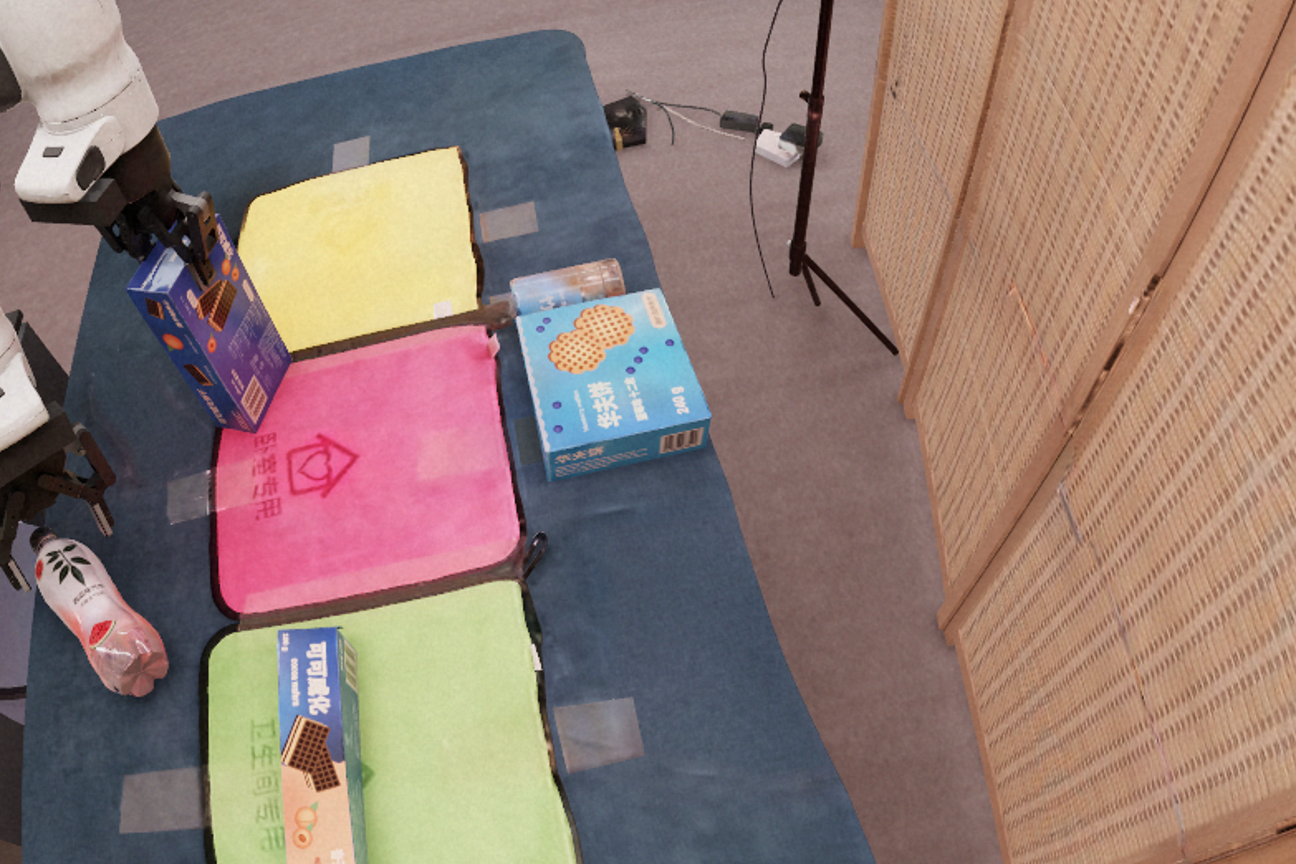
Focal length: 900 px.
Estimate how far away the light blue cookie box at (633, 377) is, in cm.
82.3
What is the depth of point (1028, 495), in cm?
108.3
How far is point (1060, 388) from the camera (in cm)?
99.5
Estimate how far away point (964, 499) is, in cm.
136.9
